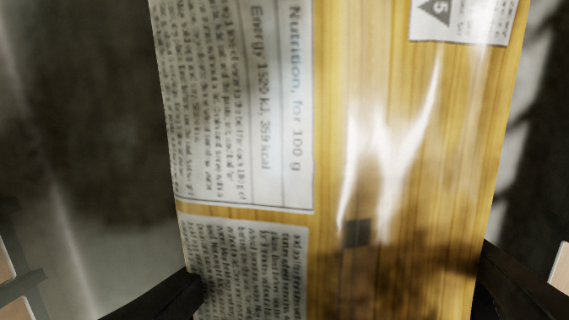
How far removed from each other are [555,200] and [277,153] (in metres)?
0.12

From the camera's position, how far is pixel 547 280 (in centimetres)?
9.9

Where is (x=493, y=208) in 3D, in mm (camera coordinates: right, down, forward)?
(101, 23, 118)

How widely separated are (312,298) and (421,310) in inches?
1.16

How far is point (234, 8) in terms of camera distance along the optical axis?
58 mm

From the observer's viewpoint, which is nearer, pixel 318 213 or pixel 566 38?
pixel 318 213

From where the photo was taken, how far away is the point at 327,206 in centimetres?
5.9

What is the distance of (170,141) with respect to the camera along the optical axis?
72 millimetres

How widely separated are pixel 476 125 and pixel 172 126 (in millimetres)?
70

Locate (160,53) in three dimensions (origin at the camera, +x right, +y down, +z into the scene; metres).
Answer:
(-0.025, -0.022, 0.069)

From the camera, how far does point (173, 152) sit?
0.07 meters

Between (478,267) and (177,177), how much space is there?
3.27 inches

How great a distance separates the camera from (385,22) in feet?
0.18

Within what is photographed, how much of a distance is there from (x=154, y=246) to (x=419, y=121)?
0.469 feet

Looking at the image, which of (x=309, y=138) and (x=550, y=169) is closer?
(x=309, y=138)

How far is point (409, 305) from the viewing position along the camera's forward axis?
64mm

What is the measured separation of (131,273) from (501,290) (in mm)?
168

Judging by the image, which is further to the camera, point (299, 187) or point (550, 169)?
point (550, 169)

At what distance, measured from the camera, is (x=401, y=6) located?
0.05m

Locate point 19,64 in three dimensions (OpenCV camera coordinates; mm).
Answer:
(-102, -36, 137)

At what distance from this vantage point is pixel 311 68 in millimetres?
56
